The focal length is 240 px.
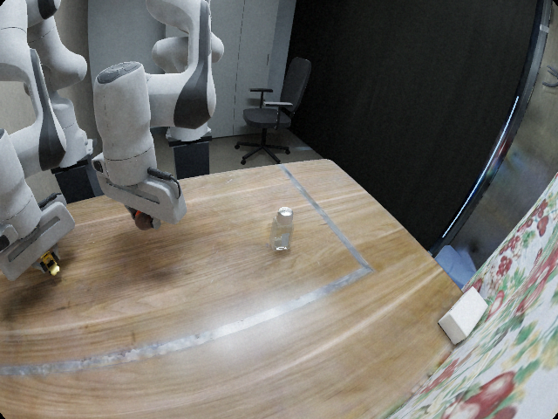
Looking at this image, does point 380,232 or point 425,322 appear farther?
point 380,232

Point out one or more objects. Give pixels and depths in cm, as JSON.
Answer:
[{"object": "clear glass shaker", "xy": [283, 235], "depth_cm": 48.2}, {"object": "white power socket box", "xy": [454, 320], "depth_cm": 35.5}, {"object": "toy car", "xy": [49, 263], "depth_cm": 32.5}]

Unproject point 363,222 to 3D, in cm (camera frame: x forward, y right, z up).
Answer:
(62.5, 23.1, -3.5)

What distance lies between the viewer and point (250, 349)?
340 millimetres

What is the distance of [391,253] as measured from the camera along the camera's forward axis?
21.50 inches

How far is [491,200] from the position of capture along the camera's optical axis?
116.8cm

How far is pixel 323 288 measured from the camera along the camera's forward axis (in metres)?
0.451

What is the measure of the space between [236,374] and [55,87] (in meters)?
0.951

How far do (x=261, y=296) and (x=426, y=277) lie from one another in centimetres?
40.6

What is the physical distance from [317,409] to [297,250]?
0.331 metres

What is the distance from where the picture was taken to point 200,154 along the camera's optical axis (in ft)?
2.915

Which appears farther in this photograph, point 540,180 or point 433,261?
point 540,180

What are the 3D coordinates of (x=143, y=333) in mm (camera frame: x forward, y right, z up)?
(321, -231, -212)

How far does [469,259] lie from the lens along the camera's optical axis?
4.521 feet

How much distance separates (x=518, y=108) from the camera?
82.9cm

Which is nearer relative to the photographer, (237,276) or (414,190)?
(237,276)

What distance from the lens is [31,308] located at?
26.8 centimetres

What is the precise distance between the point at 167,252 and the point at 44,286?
12.59 inches
